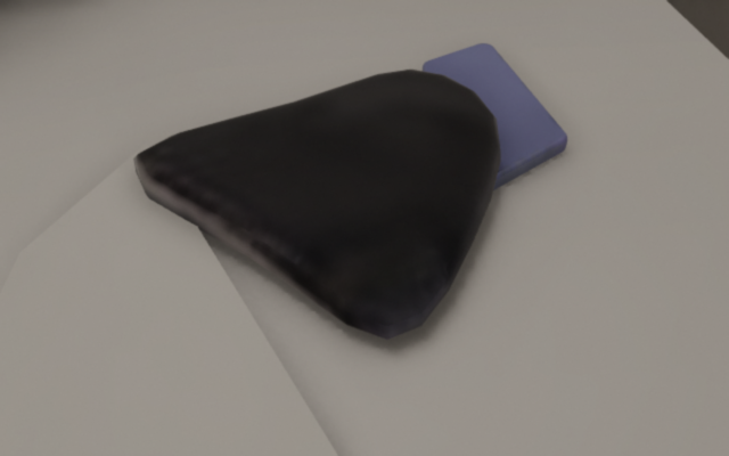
Q: Who is nearer to the camera, point <263, 392> or point <114, 226>?
A: point <263, 392>
Q: Which is further off, point <46, 396> or point <149, 243>?
A: point <149, 243>
Q: If you stretched a string from point <46, 396> straight to point <149, 243>, how long would it be?
A: 4.5 centimeters
Q: distance from point <263, 392> to point <114, 226>?
A: 7.1 centimeters
Q: Need depth of point <46, 245> from the camera.
A: 16.2 centimeters
Q: camera to point <365, 233> distance pls
A: 14.2 centimeters
